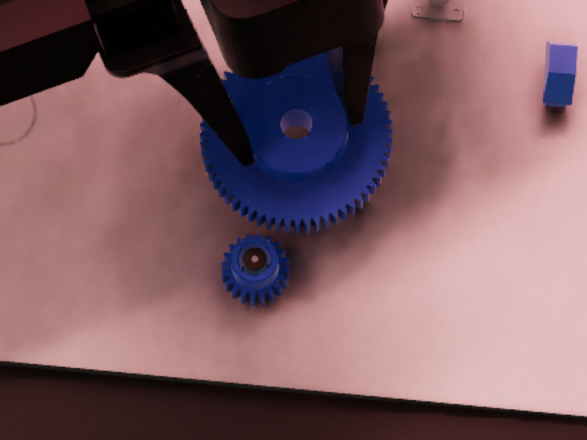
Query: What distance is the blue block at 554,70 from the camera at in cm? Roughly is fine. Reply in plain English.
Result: Roughly 96 cm from the viewpoint.
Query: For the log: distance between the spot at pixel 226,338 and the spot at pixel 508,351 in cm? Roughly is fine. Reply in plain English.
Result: roughly 9 cm
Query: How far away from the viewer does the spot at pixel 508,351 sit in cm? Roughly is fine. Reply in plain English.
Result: About 96 cm.
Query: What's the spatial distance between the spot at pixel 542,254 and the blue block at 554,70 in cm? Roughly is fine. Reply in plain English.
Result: Close to 6 cm.
